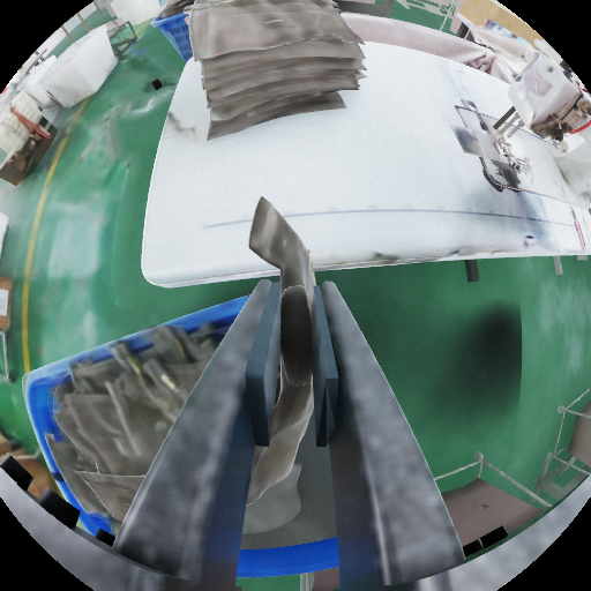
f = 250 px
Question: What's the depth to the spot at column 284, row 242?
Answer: 10 cm

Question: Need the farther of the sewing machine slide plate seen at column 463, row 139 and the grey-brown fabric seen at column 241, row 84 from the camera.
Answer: the sewing machine slide plate

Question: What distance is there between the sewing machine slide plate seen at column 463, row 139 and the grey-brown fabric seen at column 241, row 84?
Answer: 35 cm

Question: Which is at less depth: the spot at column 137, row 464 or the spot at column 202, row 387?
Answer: the spot at column 202, row 387

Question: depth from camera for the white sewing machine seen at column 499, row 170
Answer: 28 cm

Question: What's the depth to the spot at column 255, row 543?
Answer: 29 cm

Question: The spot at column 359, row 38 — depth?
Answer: 18 cm

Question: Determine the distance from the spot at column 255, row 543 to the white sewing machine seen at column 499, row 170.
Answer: 79 cm

